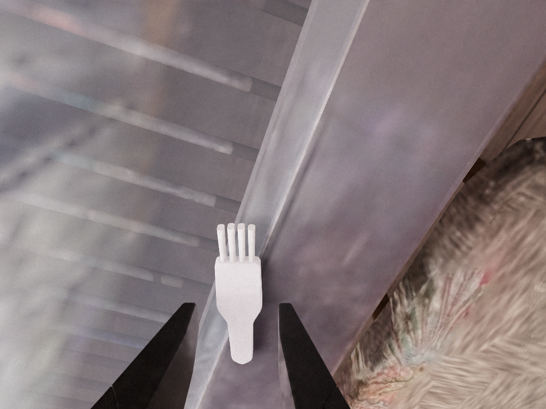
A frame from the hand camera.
Question: Please tell me the depth of the surface at (x=371, y=298) as seen from the camera. Answer in centimetres.
Answer: 12.5 cm

Question: For this image, determine the depth of the small white brush seen at (x=236, y=273). Answer in centimetres.
Answer: 11.4 cm

Question: Which sits closer to the camera, the surface at (x=463, y=392) or the surface at (x=253, y=311), in this frame?
Answer: The surface at (x=253, y=311)

Question: Please tell me the depth of the surface at (x=358, y=357) as seen from the camera. Answer in centimetres.
Answer: 31.7 cm

